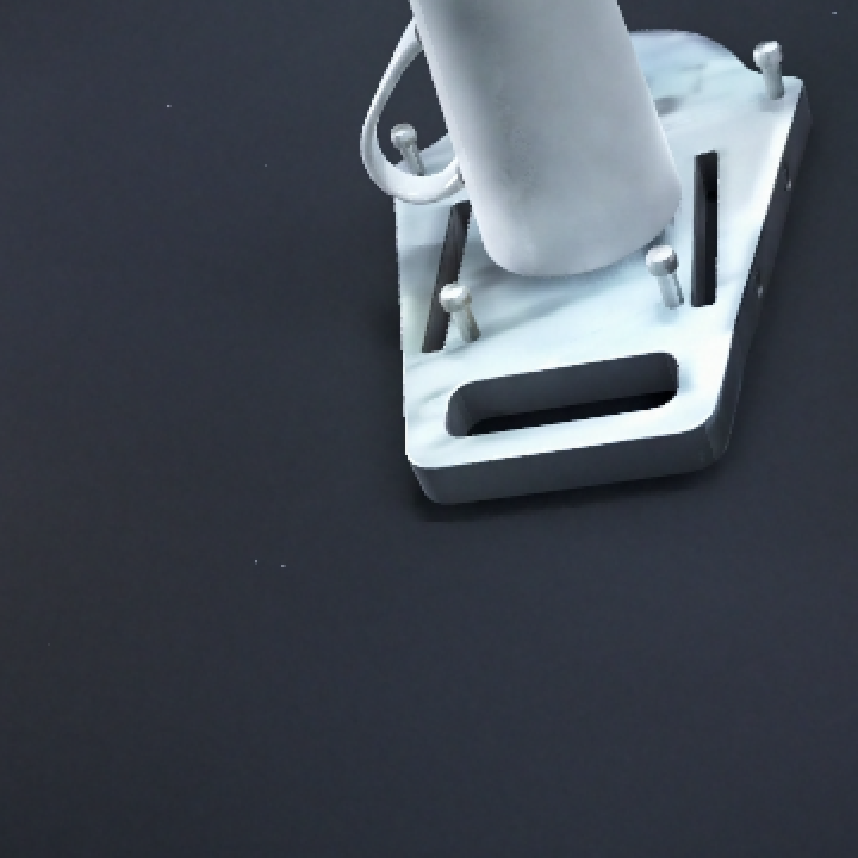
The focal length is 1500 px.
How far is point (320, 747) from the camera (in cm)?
49.5
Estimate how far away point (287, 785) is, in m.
0.488
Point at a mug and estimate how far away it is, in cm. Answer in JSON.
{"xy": [563, 189], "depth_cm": 56.8}
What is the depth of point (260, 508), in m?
0.590
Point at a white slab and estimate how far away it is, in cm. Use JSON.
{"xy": [623, 313], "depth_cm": 57.0}
